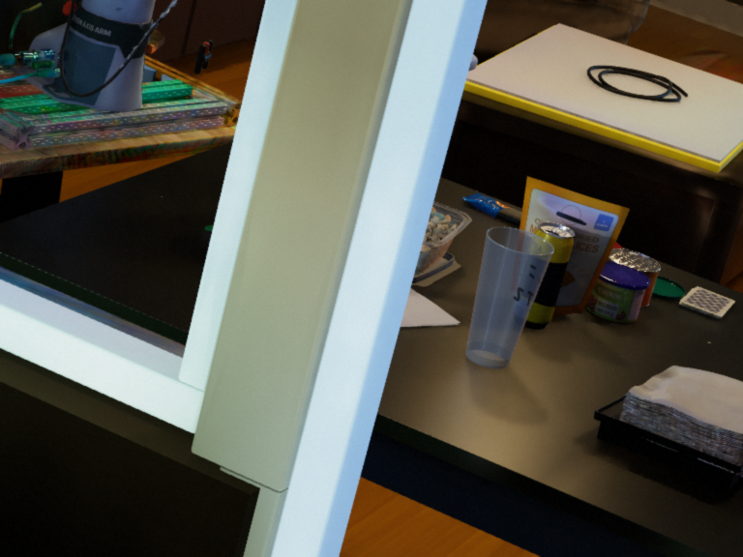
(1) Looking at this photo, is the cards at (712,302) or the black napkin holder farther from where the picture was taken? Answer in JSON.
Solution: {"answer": "cards"}
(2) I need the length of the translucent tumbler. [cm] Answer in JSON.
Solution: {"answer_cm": 19}
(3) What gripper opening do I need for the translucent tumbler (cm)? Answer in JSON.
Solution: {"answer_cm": 8}
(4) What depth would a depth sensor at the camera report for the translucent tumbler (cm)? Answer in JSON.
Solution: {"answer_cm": 326}
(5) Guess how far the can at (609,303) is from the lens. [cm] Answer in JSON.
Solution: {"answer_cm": 357}
